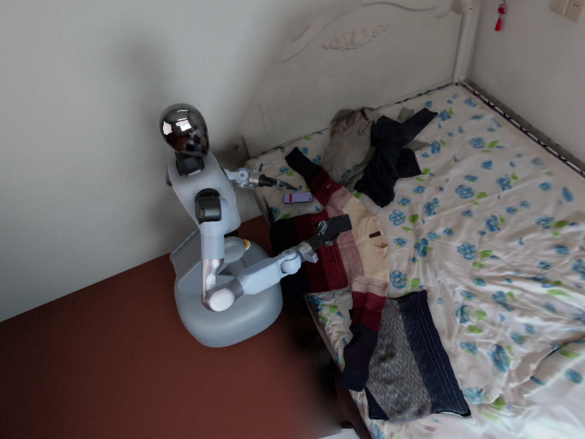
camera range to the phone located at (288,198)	2.35 meters
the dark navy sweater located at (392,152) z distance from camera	2.37 meters
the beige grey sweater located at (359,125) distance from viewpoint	2.58 meters
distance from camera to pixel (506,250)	1.97 meters
